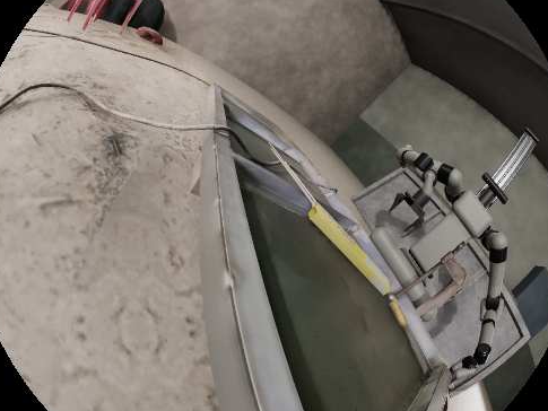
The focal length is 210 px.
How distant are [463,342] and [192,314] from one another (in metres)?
1.510

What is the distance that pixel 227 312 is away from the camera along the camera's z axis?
0.161 m

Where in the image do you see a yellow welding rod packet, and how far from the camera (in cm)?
(362,261), 54.5 cm

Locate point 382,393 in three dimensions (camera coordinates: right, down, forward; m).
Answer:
(0.184, 0.322, 0.226)

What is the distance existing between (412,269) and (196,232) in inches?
31.39

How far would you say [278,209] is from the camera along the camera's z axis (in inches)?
20.22

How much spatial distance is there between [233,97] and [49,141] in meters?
1.356

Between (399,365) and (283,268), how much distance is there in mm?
364

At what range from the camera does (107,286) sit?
21.7 cm

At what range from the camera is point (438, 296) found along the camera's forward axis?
46.7 cm

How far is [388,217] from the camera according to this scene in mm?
1595

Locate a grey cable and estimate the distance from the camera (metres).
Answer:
[161, 124], 0.407 metres

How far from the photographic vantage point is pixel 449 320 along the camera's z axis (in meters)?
0.872

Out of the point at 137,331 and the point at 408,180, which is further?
the point at 408,180

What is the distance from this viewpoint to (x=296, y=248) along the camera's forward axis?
1.398 ft

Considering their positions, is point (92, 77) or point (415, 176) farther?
point (415, 176)

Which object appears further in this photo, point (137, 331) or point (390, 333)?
point (390, 333)

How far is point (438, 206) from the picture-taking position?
1320mm

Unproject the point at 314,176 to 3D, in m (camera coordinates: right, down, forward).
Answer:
(0.215, -0.152, 1.099)
